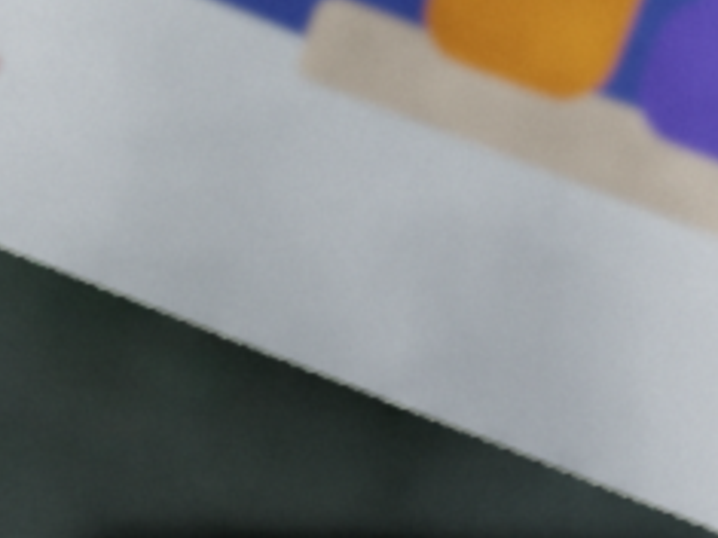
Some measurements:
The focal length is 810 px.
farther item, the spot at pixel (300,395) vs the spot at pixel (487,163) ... spot at pixel (300,395)
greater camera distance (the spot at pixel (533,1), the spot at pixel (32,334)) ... spot at pixel (32,334)
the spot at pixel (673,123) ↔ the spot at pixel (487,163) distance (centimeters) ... 2
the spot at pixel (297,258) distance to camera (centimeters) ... 9
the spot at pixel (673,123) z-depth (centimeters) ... 9
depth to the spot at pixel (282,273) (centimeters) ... 9
